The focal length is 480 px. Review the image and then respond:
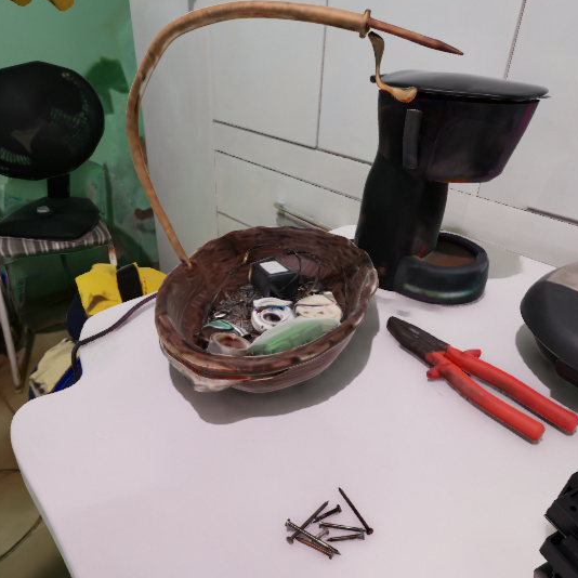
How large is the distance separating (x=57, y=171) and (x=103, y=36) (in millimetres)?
672

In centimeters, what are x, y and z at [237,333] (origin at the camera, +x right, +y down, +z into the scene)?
(-5.3, 4.6, 49.4)

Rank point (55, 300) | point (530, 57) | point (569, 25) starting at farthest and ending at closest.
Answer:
1. point (55, 300)
2. point (530, 57)
3. point (569, 25)

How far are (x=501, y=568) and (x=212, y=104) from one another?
121.9 cm

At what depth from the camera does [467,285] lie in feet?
2.027

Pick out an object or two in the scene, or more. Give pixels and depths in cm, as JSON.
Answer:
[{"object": "red pliers", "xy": [431, 354], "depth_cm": 50.9}, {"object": "brown wicker basket", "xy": [226, 251], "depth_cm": 62.5}, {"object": "black coffee maker", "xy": [467, 107], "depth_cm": 52.9}, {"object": "long black cord", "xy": [115, 326], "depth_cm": 54.8}]

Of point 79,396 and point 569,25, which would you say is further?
point 569,25

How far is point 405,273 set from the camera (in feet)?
2.080

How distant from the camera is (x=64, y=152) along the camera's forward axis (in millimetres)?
1315

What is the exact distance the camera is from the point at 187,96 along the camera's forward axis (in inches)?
53.24

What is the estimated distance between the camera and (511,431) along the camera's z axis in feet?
1.445

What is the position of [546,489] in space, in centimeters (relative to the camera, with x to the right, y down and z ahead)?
(20.7, 16.2, 38.6)

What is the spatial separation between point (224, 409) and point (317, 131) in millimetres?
760

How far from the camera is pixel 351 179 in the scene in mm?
1023

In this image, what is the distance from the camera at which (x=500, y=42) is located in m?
0.732

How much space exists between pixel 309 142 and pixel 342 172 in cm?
11.2

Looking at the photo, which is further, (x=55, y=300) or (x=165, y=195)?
(x=55, y=300)

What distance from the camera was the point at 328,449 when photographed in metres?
0.412
